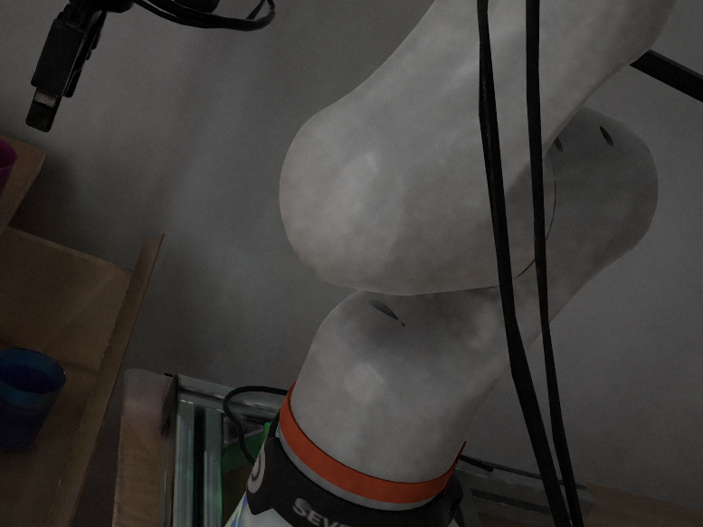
<question>Report the point-to-point distance between the blue cup near x=27, y=409 and the spot at pixel x=299, y=32.</question>
<answer>about 1.6 ft</answer>
<question>how far away is the blue cup near x=27, y=409 from the camera in this shot</question>
<answer>about 4.1 ft</answer>
<question>I'd like to know which is nearer the camera: the spot at pixel x=266, y=403 or the spot at pixel x=262, y=308.</question>
<answer>the spot at pixel x=266, y=403</answer>
<question>Depth-wise, the spot at pixel x=555, y=151 or the spot at pixel x=234, y=146: which comes first?</question>
<answer>the spot at pixel x=555, y=151</answer>
<question>The spot at pixel x=266, y=403 to the spot at pixel x=234, y=146, how far?</question>
<answer>about 1.3 ft</answer>
<question>Roughly how far is the spot at pixel x=86, y=75 from the spot at pixel x=262, y=308 in the actual scene?</question>
<answer>about 1.1 ft</answer>
<question>Given 3 ft, is the spot at pixel x=299, y=32 nearer the camera than that? True or false?</question>
<answer>false</answer>
